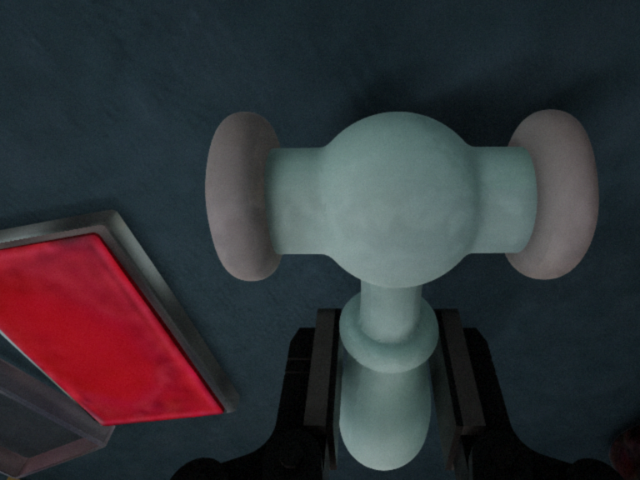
In the pointing direction, the distance still to close between the jaws and the red flat case @ <82, 325> is 40 millimetres.
Relative to the end effector, the red flat case @ <82, 325> falls on the left.
